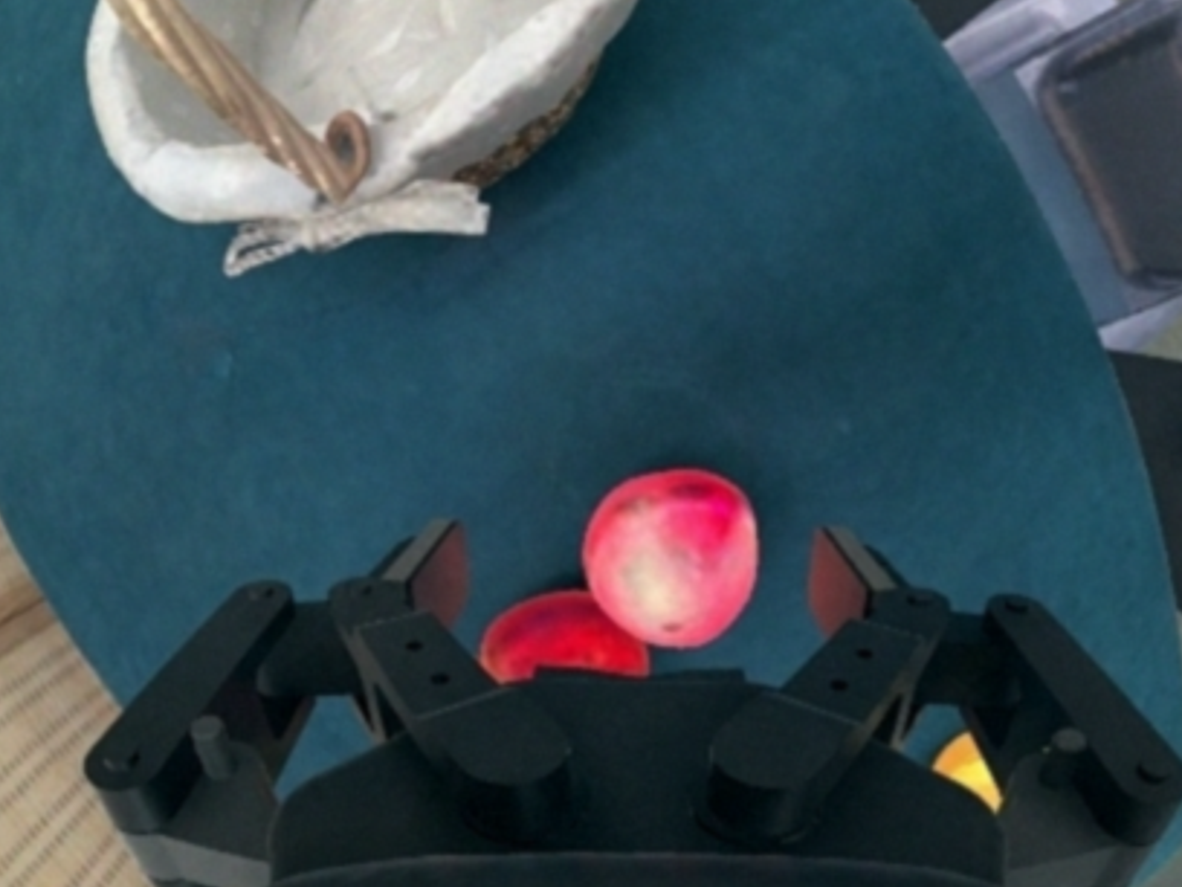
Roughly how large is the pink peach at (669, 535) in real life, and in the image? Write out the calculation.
True span ~ 7.0 cm
Opposite edges: (669, 473), (669, 646)
Apparent span = 646 - 473 = 173 px
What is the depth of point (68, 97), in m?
0.236
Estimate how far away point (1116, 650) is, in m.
0.318
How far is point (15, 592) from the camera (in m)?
0.392
